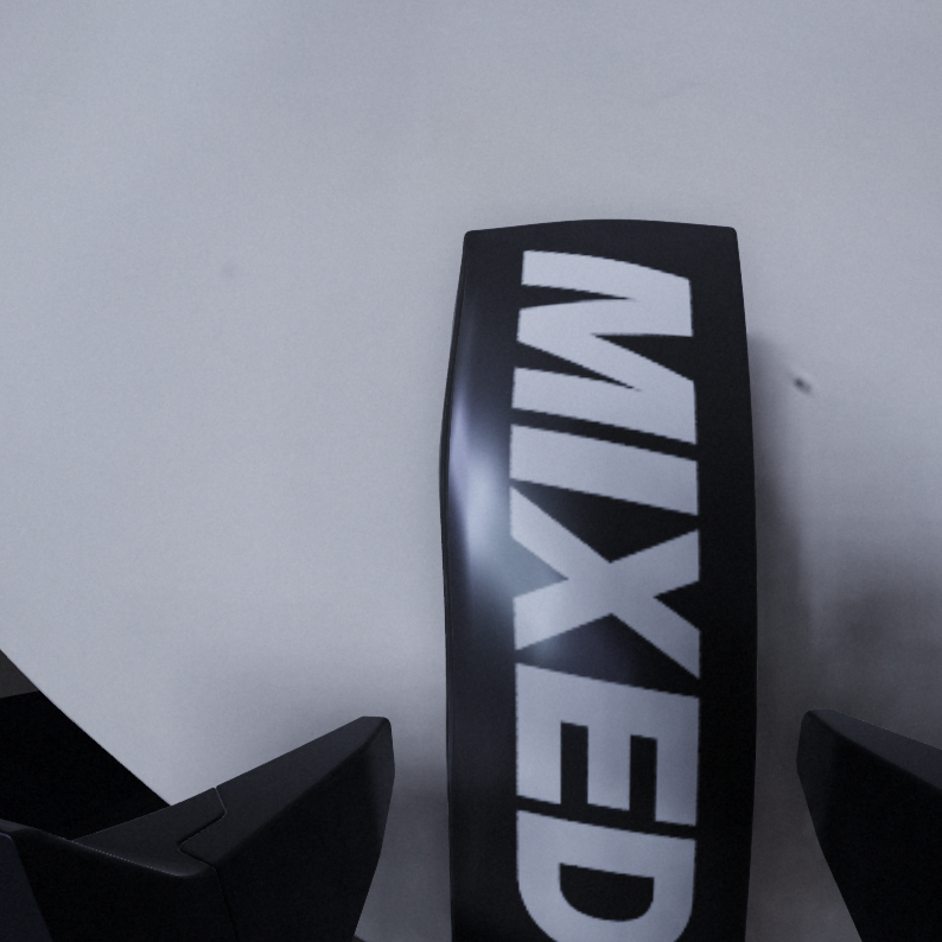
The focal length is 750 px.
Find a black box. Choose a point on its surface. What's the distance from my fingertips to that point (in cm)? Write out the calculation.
Where the fingertips would meet: pixel (599, 753), depth ≈ 10.5 cm
Black box: pixel (541, 462), depth ≈ 9.5 cm
Ahead = object depth − fingertip depth = 9.5 − 10.5 = -1.0 cm
Right of the fingertips ≈ -0.8 cm
Down from the fingertips ≈ -4.3 cm
Total distance = √(ahead² + right² + down²) = √((-1.0)² + (-0.8)² + (-4.3)²) = 4.5 cm
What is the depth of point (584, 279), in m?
0.098
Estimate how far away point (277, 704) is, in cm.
13.1
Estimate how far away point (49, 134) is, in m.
0.145
